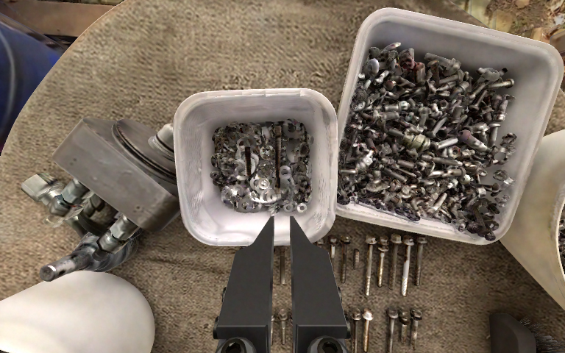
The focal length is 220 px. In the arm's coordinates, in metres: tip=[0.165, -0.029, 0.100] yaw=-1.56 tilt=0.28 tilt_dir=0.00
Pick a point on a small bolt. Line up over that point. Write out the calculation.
Small bolt: at (439, 145)
Spot straight below the gripper: (282, 193)
Offset right in the image ≈ 0.122 m
Offset up in the image ≈ 0.040 m
Image right, in the arm's axes = (cos(yaw), sin(yaw)) = (cos(-1.56), sin(-1.56)) = (0.011, -1.000)
Image up, in the arm's axes = (-sin(yaw), cos(yaw)) = (1.000, 0.011)
Move = offset right · image right + offset up · image up = 0.122 · (0.011, -1.000) + 0.040 · (1.000, 0.011) = (0.041, -0.122) m
New position = tip + move = (0.165, -0.029) + (0.041, -0.122) = (0.206, -0.151) m
Distance to move = √(0.041² + (-0.122)²) = 0.129 m
Lined up before the move (within 0.02 m)? 0.129 ≥ 0.02, so no
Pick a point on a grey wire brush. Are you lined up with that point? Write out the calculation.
Grey wire brush: at (502, 327)
Spot straight below the gripper: (282, 193)
Offset right in the image ≈ 0.205 m
Offset up in the image ≈ -0.127 m
Image right, in the arm's axes = (cos(yaw), sin(yaw)) = (cos(-1.56), sin(-1.56)) = (0.011, -1.000)
Image up, in the arm's axes = (-sin(yaw), cos(yaw)) = (1.000, 0.011)
Move = offset right · image right + offset up · image up = 0.205 · (0.011, -1.000) + (-0.127) · (1.000, 0.011) = (-0.125, -0.206) m
New position = tip + move = (0.165, -0.029) + (-0.125, -0.206) = (0.040, -0.235) m
Distance to move = √((-0.125)² + (-0.206)²) = 0.241 m
Lined up (within 0.02 m)? 0.241 ≥ 0.02, so no
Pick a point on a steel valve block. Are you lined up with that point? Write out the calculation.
Steel valve block: at (128, 202)
Spot straight below the gripper: (282, 193)
Offset right in the image ≈ -0.097 m
Offset up in the image ≈ 0.004 m
Image right, in the arm's axes = (cos(yaw), sin(yaw)) = (cos(-1.56), sin(-1.56)) = (0.011, -1.000)
Image up, in the arm's axes = (-sin(yaw), cos(yaw)) = (1.000, 0.011)
Move = offset right · image right + offset up · image up = -0.097 · (0.011, -1.000) + 0.004 · (1.000, 0.011) = (0.003, 0.097) m
New position = tip + move = (0.165, -0.029) + (0.003, 0.097) = (0.168, 0.068) m
Distance to move = √(0.003² + 0.097²) = 0.097 m
Lined up (within 0.02 m)? 0.097 ≥ 0.02, so no
